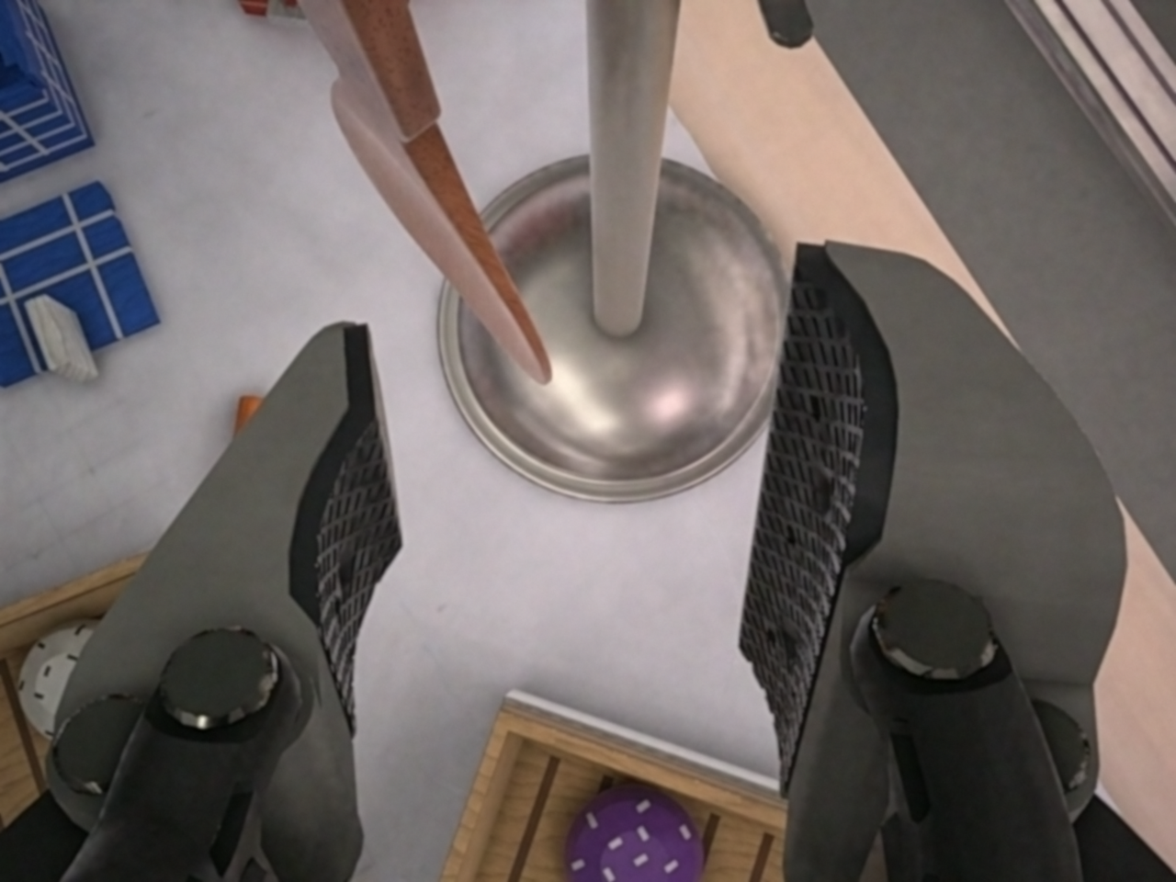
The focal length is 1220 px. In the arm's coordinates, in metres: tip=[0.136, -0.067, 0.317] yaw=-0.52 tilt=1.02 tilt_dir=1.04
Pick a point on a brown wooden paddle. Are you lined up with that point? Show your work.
Brown wooden paddle: pixel (371, 76)
Going straight down, the gripper lands at: (589, 544)
Error right in the picture ≈ -0.029 m
Error up in the picture ≈ 0.047 m
Picture right, in the arm's axes = (cos(yaw), sin(yaw)) = (cos(-0.52), sin(-0.52)) = (0.868, -0.497)
Picture up, in the arm's axes = (-sin(yaw), cos(yaw)) = (0.497, 0.868)
Move = error right × picture right + error up × picture up = -0.029 × (0.868, -0.497) + 0.047 × (0.497, 0.868) = (-0.002, 0.055) m
New position = tip + move = (0.136, -0.067) + (-0.002, 0.055) = (0.134, -0.012) m
Distance to move = √((-0.002)² + 0.055²) = 0.055 m
Lined up (within 0.02 m)? 0.055 ≥ 0.02, so no
